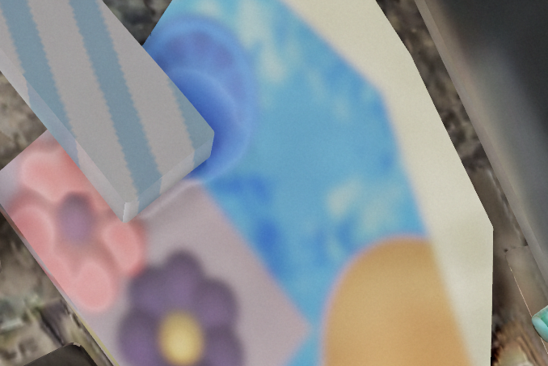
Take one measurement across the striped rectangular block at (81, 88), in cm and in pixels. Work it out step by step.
Actual size ≈ 4.5 cm
Edges: (41, 121), (138, 42)
Size in pixels = √((138 - 41)² + (121 - 42)²) = 125 px
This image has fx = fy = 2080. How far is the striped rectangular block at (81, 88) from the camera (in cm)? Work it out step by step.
Distance = focal length × actual size / size in pixels = 2080 × 4.5 / 125 = 74.9 cm
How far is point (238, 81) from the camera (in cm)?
76.9
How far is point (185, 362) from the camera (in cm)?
72.6
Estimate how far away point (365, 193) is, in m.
0.754
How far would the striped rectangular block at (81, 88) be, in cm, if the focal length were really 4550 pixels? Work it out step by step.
Distance = focal length × actual size / size in pixels = 4550 × 4.5 / 125 = 163.8 cm
